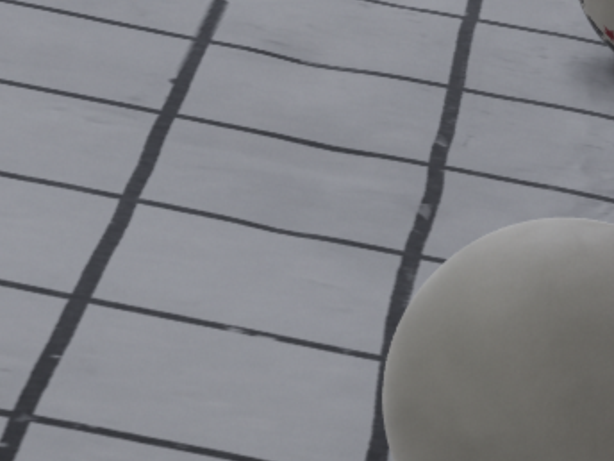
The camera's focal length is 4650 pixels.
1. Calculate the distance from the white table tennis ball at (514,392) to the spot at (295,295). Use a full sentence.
As the crow flies, the white table tennis ball at (514,392) to the spot at (295,295) is 4.2 inches.
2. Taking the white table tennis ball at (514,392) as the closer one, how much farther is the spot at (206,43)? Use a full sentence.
Seen from the camera, the spot at (206,43) lies further off than the white table tennis ball at (514,392) by about 8.7 inches.
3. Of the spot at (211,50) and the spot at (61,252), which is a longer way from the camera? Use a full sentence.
Seen from the camera, of the spot at (211,50) and the spot at (61,252) the further one is the spot at (211,50).
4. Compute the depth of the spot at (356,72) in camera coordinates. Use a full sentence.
The spot at (356,72) appears at a camera distance of 27.9 inches.
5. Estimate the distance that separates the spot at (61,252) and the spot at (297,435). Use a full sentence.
Measured point to point, the spot at (61,252) and the spot at (297,435) are 2.5 inches apart.
